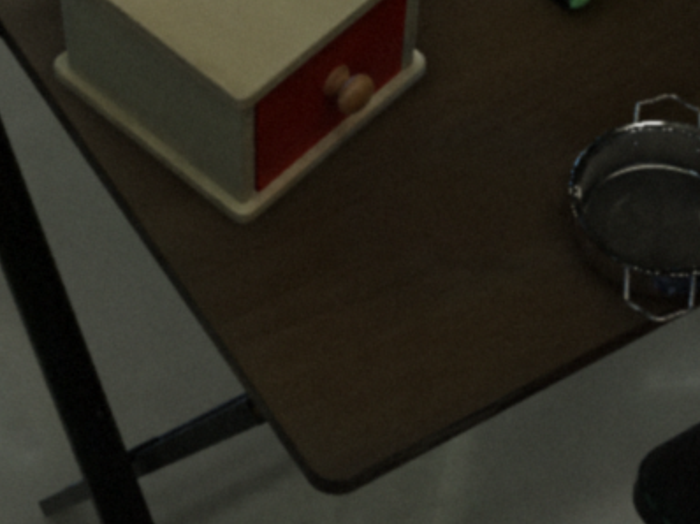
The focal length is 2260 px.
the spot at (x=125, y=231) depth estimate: 2.03m
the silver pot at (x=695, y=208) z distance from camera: 1.20m
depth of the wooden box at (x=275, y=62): 1.11m
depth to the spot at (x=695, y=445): 1.05m
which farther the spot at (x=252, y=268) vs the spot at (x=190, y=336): the spot at (x=190, y=336)
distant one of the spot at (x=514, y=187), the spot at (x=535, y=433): the spot at (x=535, y=433)
